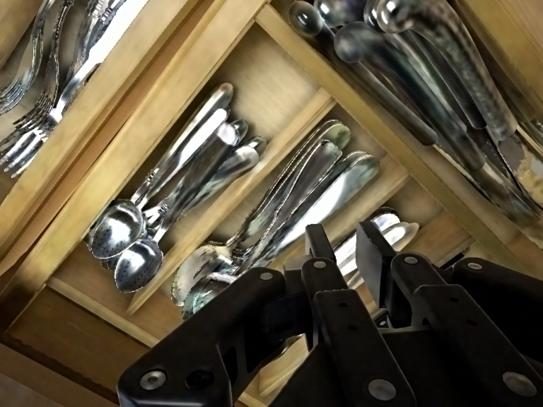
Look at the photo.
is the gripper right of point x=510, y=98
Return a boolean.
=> False
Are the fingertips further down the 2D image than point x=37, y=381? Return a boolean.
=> False.
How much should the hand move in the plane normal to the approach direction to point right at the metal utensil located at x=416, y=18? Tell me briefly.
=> Move 3.7 cm right and 9.7 cm up.
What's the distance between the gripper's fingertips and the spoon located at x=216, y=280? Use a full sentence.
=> The Euclidean distance from the gripper fingertips to the spoon located at x=216, y=280 is 14.8 cm.
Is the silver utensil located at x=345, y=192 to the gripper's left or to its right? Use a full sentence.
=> From the hand's current position, the silver utensil located at x=345, y=192 is to the right.
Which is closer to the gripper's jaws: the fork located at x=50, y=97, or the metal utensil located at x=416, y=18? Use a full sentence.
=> Of the two candidates, the fork located at x=50, y=97 and the metal utensil located at x=416, y=18, the one nearest the TCP is the metal utensil.
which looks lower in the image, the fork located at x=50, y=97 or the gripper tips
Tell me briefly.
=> The gripper tips are lower in the image.
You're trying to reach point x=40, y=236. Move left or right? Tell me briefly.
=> Relative to the gripper, point x=40, y=236 is on the left.
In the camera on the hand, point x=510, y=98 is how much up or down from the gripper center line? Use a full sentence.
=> According to the wrist camera, point x=510, y=98 sits relative to the claw's center line at 6.0 cm up.
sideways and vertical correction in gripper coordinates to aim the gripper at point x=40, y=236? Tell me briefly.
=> Shift 22.9 cm left and 6.1 cm down.
